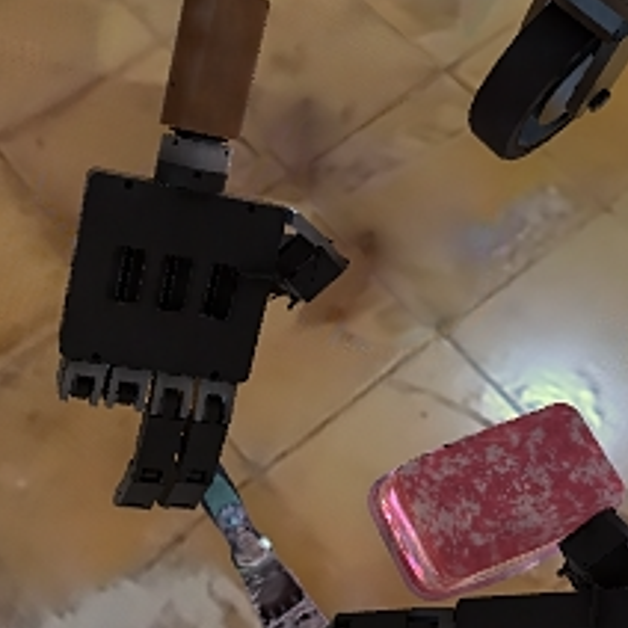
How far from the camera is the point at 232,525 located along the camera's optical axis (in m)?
0.630

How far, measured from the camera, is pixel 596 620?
467mm

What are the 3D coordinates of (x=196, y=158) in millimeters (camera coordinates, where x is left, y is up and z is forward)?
(72, 92, 494)

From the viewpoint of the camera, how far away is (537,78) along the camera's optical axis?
68.4 centimetres

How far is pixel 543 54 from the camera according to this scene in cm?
68.0

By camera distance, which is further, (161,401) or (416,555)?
(416,555)

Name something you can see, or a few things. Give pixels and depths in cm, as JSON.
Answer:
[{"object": "putty knife", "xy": [294, 620], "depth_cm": 62.1}]

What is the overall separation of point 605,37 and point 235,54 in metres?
0.310

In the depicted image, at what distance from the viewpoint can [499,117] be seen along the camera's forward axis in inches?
28.27

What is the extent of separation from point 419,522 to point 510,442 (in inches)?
3.45

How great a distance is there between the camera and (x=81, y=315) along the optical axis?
503 mm

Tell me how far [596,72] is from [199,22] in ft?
1.187

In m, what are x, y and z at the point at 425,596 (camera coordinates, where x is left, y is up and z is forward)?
(-0.078, -0.211, 0.635)

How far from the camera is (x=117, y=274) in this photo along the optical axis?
1.678 ft

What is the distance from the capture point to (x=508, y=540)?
581 millimetres
